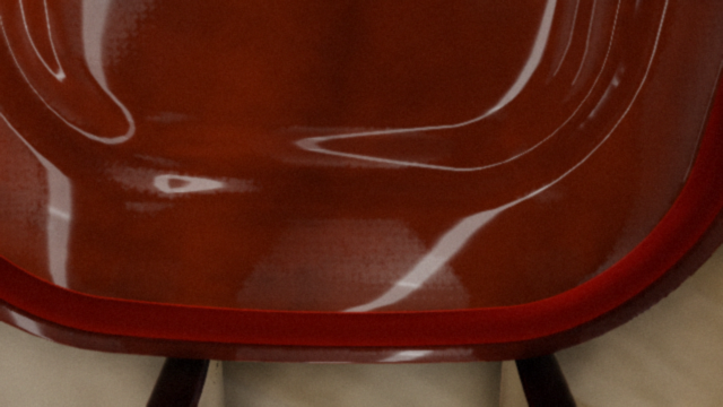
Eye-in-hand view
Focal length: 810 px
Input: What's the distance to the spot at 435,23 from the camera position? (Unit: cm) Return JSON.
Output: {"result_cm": 9}
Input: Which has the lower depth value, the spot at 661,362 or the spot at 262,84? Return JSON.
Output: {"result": "spot at 262,84"}
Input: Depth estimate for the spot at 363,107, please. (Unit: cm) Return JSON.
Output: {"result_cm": 10}
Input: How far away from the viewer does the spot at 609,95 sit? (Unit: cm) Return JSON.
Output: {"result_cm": 10}
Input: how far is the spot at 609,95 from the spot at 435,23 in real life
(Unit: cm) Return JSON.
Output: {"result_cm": 2}
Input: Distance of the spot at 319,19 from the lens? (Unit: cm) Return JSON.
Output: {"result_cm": 9}
